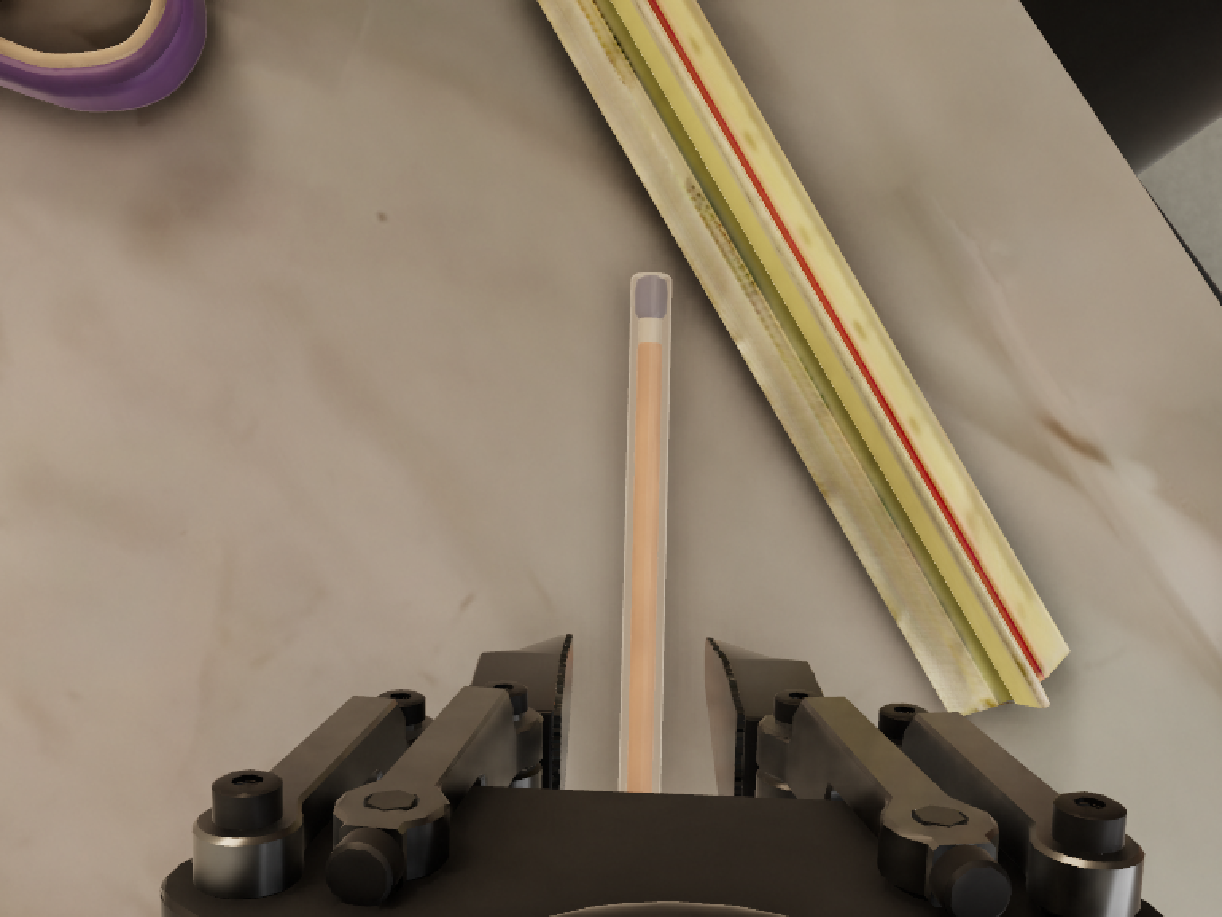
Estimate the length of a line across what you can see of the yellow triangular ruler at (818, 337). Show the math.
Physical size ≈ 2.5 cm
Endpoints: (754, 375), (872, 307)
Apparent size = sqrt((872 - 754)^2 + (375 - 307)^2) = 136 px
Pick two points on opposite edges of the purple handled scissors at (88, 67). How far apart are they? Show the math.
Physical size ≈ 3.8 cm
Endpoints: (7, 87), (205, 40)
Apparent size = sqrt((205 - 7)^2 + (87 - 40)^2) = 204 px
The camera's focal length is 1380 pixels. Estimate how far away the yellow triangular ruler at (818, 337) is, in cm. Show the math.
Distance from the camera = focal length * physical size / apparent size = 1380 * 2.5 / 136 = 25.4 cm
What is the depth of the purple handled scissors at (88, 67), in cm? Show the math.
Distance from the camera = focal length * physical size / apparent size = 1380 * 3.8 / 204 = 25.7 cm
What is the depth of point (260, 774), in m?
0.128
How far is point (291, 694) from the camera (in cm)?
26.2
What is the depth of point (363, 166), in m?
0.268
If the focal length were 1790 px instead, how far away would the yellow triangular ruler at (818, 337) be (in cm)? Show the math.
Distance from the camera = focal length * physical size / apparent size = 1790 * 2.5 / 136 = 32.9 cm
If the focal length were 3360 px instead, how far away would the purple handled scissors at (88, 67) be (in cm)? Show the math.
Distance from the camera = focal length * physical size / apparent size = 3360 * 3.8 / 204 = 62.6 cm
